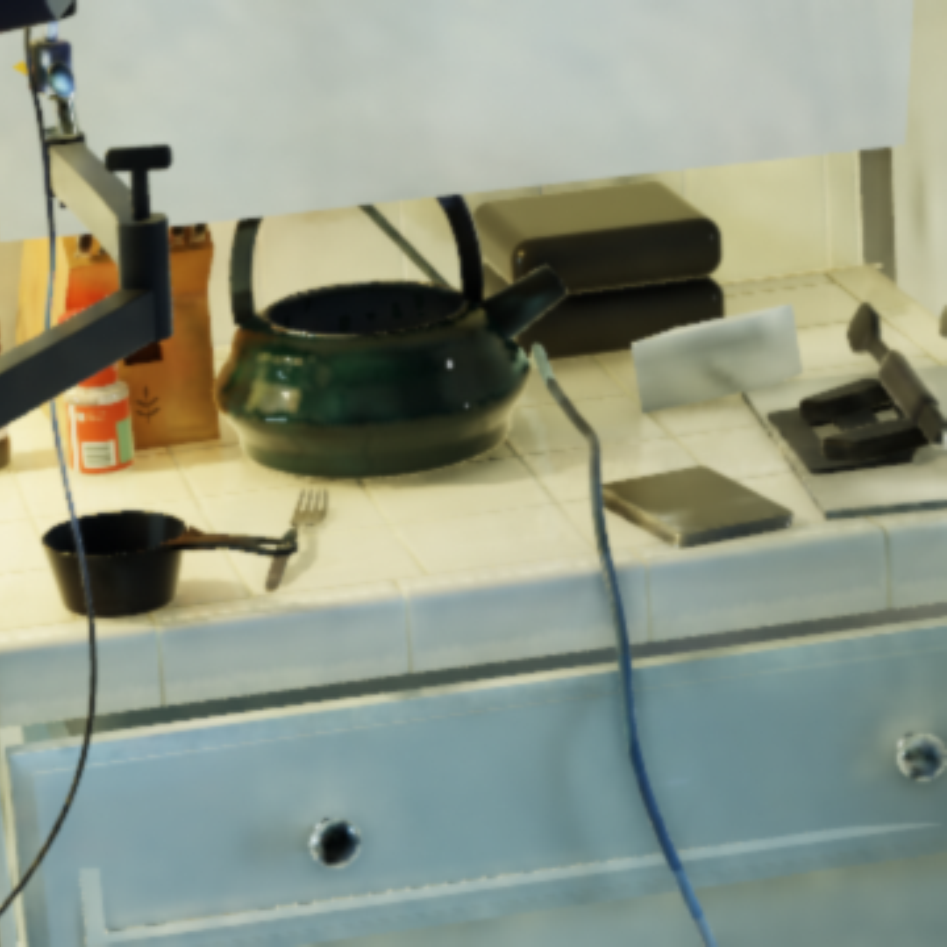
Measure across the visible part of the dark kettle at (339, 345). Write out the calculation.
Actual size: about 21.1 cm
Endpoints: (226, 358), (533, 323)
Apparent size = sqrt((533 - 226)^2 + (358 - 323)^2) = 309 px
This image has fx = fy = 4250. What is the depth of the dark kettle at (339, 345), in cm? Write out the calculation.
Depth = focal length * actual size / apparent size = 4250 * 21.1 / 309 = 290.2 cm
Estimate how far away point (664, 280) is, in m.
3.095
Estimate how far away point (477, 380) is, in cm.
285.0
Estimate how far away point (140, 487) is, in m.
2.897
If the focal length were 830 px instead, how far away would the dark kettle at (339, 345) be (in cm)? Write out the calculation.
Depth = focal length * actual size / apparent size = 830 * 21.1 / 309 = 56.7 cm
